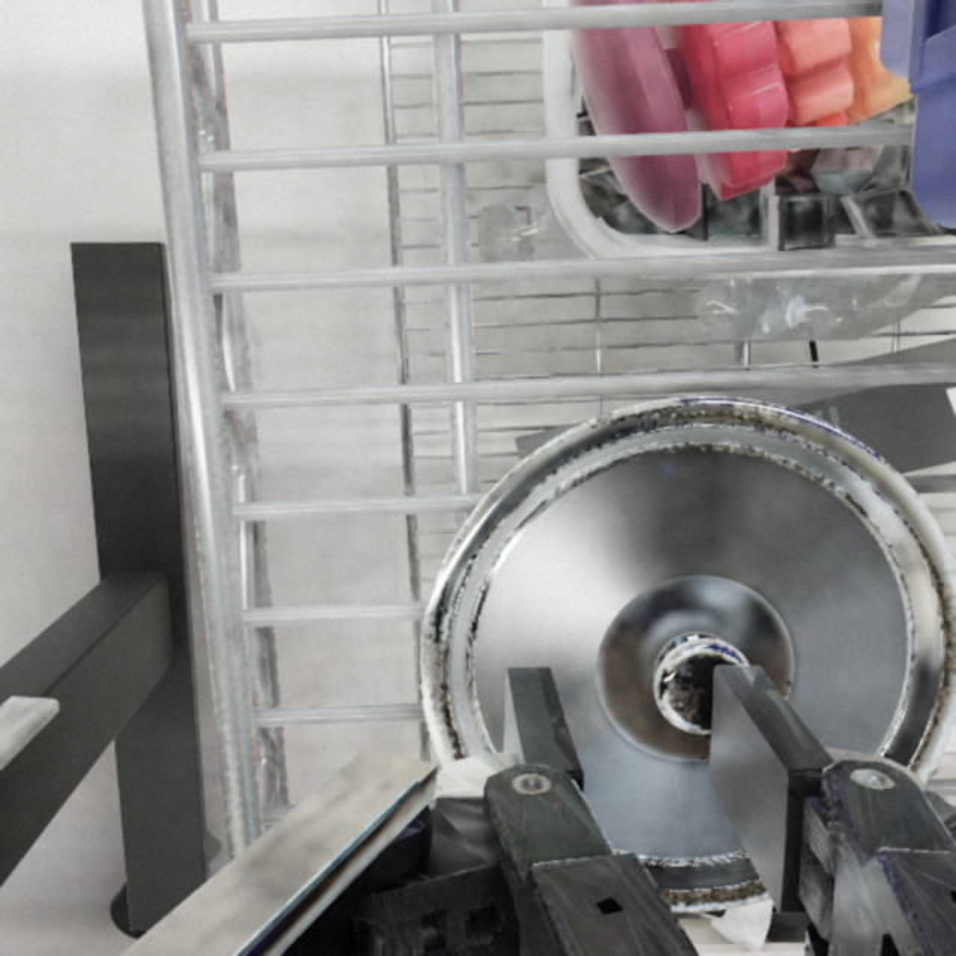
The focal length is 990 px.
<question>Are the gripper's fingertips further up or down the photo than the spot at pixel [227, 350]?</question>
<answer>Down.</answer>
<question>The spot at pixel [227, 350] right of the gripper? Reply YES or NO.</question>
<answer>NO.</answer>
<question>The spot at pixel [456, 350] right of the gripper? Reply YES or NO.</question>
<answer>NO.</answer>
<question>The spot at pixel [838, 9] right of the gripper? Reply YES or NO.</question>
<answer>YES.</answer>
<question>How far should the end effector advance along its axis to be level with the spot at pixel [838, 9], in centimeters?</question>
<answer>1.5 cm.</answer>
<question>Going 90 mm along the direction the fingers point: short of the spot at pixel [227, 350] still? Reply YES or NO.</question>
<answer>NO.</answer>
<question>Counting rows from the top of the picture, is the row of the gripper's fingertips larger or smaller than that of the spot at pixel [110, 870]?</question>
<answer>Smaller.</answer>
